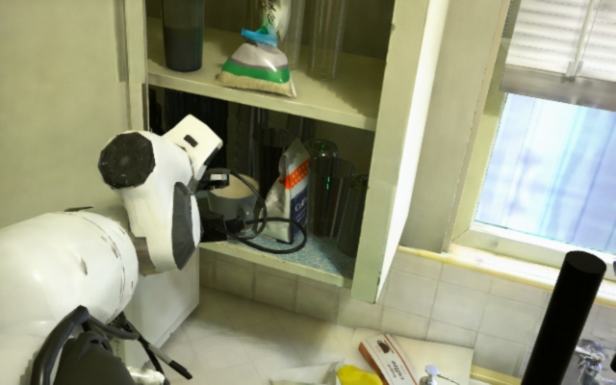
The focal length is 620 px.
Euclidean the drinking glass at pixel (324, 50)–the dark cup at pixel (186, 45) (inches): 9
the point at (453, 227)/the point at (300, 251) closer to camera: point at (300, 251)
camera-to-drinking glass at pixel (324, 50) distance (inches): 41
Distance (the point at (336, 270), the point at (453, 227)) (inches): 14
the dark cup at pixel (186, 45) depth (inches): 40
